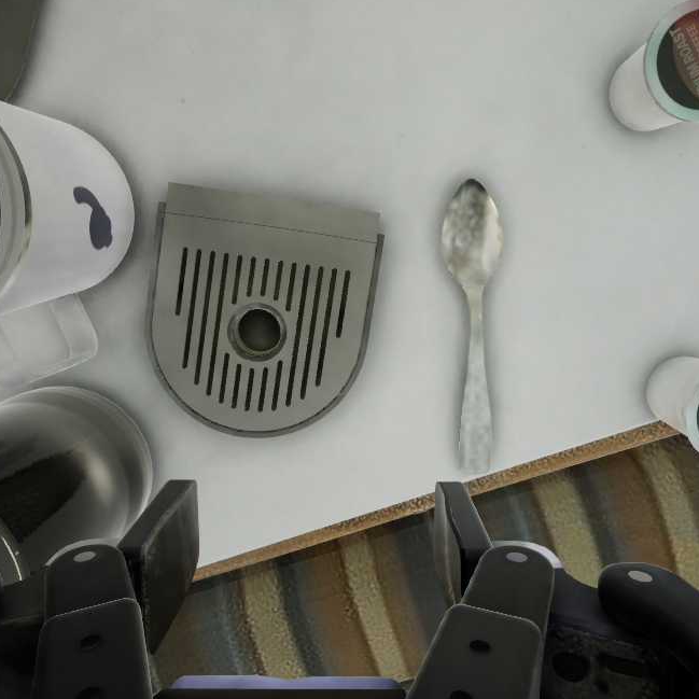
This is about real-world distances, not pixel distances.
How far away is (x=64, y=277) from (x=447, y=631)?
21.9cm

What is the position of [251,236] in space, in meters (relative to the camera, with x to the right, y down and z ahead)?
(-0.046, -0.053, 0.264)

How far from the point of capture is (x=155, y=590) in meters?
0.110

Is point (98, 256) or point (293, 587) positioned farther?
point (293, 587)

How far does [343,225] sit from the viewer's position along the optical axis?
0.264m

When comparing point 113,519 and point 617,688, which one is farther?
point 113,519

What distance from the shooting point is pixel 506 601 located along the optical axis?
0.280 feet

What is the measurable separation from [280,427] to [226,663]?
0.672 ft

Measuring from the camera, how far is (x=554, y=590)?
0.098 meters

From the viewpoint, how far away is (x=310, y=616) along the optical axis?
0.376m

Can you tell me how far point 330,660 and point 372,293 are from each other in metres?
0.258

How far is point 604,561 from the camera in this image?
369mm

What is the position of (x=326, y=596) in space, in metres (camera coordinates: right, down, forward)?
(-0.015, 0.161, 0.375)

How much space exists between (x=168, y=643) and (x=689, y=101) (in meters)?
0.424

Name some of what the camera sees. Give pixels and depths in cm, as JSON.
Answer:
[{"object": "silver spoon", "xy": [479, 236], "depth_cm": 28.9}, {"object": "white coffee pod", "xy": [687, 374], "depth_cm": 27.4}, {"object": "white container", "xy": [77, 187], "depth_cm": 22.8}]

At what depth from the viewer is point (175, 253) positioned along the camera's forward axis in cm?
26.4

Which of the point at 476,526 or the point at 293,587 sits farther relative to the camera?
the point at 293,587

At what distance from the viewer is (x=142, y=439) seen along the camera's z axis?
0.299m
